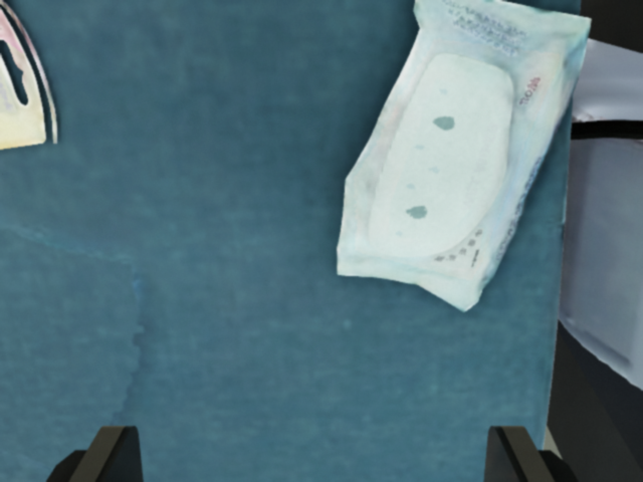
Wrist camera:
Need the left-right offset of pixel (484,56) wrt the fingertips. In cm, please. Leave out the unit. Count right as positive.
9.8
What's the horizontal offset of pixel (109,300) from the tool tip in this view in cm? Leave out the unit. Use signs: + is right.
-16.2
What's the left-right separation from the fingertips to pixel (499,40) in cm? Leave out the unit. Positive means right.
10.7
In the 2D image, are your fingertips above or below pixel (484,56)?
below
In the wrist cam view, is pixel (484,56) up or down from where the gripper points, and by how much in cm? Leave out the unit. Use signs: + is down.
-8.5
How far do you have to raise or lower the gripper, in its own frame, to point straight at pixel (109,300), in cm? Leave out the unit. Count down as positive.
9.6
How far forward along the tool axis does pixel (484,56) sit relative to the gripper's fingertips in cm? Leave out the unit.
25.7
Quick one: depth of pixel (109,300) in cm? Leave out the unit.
47.5
